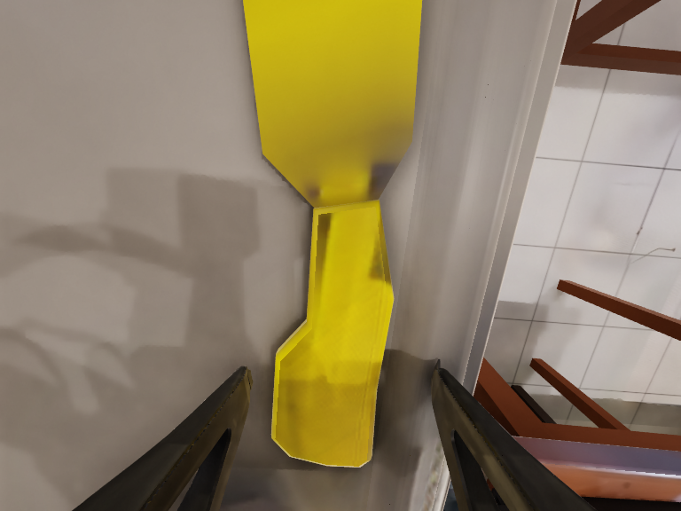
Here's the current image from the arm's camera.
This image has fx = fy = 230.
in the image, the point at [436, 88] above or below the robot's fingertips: above
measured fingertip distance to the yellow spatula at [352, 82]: 4.3 in
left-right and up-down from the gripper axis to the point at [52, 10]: left by 3.8 in / up by 5.0 in
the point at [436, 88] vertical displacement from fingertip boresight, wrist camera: up by 4.1 in
